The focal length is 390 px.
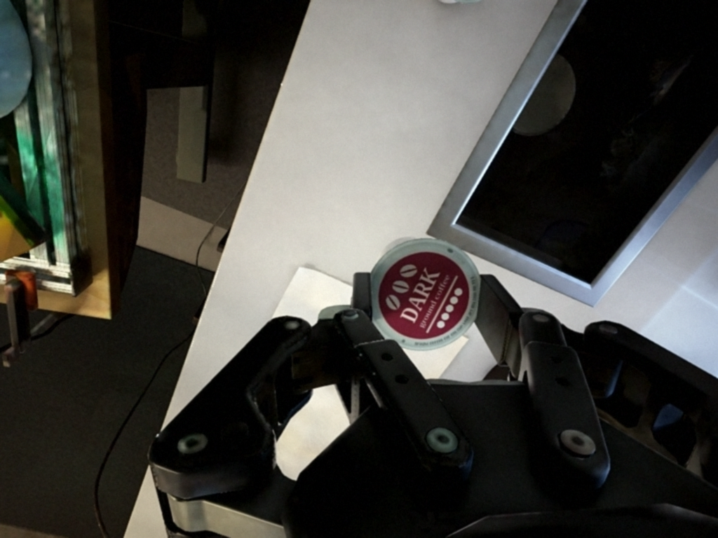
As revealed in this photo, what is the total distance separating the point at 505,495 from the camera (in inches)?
2.74

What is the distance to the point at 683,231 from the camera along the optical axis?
1.142 feet

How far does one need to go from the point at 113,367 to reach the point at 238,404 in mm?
1663

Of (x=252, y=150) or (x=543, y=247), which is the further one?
(x=252, y=150)

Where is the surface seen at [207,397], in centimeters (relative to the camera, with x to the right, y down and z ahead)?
(-3.4, 2.9, 8.8)

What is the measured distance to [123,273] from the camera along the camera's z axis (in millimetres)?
563

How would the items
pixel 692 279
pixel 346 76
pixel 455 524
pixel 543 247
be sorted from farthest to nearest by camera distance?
pixel 543 247 > pixel 692 279 > pixel 346 76 > pixel 455 524

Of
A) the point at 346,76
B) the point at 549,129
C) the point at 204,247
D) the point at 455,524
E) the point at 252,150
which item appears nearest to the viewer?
the point at 455,524

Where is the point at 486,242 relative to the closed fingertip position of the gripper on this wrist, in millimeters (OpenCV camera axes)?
(85, -33, 171)

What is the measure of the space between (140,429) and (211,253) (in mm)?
877

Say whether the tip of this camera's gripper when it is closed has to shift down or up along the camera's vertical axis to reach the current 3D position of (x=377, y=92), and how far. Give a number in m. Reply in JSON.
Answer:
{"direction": "up", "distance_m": 0.141}

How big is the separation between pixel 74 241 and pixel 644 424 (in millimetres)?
536

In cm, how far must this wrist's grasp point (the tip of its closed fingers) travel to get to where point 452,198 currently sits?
17.4

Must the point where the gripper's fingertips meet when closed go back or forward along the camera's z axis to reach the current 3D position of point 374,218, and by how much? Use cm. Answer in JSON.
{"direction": "forward", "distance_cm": 15.8}

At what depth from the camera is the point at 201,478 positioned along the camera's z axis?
0.238 feet

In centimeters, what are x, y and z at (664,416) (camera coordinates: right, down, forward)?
(8.2, 4.0, 10.5)

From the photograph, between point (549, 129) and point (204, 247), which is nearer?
point (549, 129)

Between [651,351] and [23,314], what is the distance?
23.13 inches

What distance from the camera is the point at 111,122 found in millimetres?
438

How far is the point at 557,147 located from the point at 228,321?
452 mm

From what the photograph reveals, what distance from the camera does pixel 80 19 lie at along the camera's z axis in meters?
0.375

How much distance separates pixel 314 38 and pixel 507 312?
0.238 m

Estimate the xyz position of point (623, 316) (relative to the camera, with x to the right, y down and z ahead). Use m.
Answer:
(0.262, 0.047, 0.386)

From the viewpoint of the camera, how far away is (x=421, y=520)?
2.56 inches

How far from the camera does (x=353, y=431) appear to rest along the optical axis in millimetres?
84

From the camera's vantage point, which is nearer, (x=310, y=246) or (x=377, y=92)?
(x=377, y=92)

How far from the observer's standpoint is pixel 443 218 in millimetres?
332
